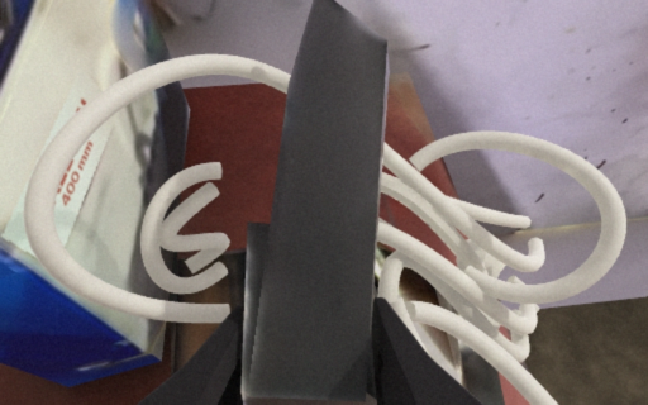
<question>Along the viewing direction, how far away is the spot at pixel <377, 101>? Report lengths in centimeters.</question>
<answer>12.1 centimeters</answer>
<question>Along the viewing direction, how far away is the spot at pixel <466, 404>? Report lengths in centimeters.</question>
<answer>7.5 centimeters</answer>
<question>Along the viewing direction, how far away is the spot at pixel <63, 22>? Report lengths in centimeters.</question>
<answer>19.9 centimeters</answer>
<question>Along the viewing direction, how far away is the spot at pixel <317, 394>? Report lengths in centimeters.</question>
<answer>10.2 centimeters</answer>
<question>Along the viewing direction, how far away is the spot at pixel <457, 217>? Report lengths in centimeters.</question>
<answer>16.1 centimeters</answer>
<question>Along the viewing direction, how far away is the spot at pixel <62, 170>? Report lengths in centimeters.</question>
<answer>11.8 centimeters</answer>
